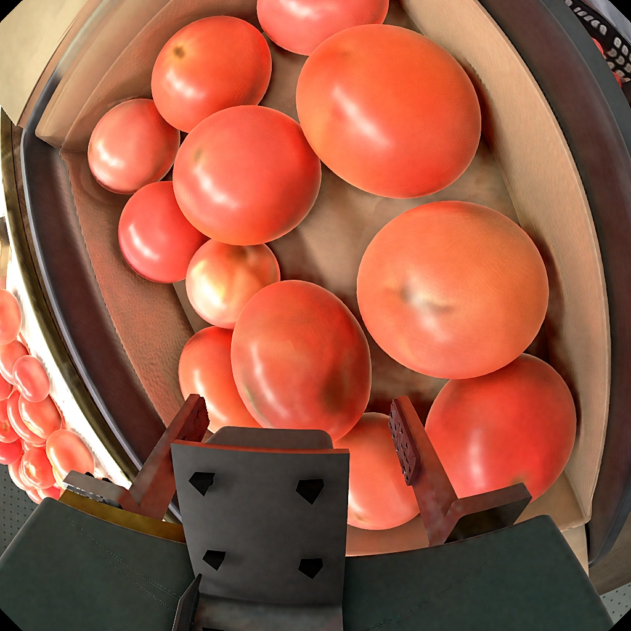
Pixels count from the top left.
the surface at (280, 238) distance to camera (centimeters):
21
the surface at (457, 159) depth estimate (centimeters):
11
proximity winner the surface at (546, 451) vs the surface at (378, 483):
surface at (546, 451)
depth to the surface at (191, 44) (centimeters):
12
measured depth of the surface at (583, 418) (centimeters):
12
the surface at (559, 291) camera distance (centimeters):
12
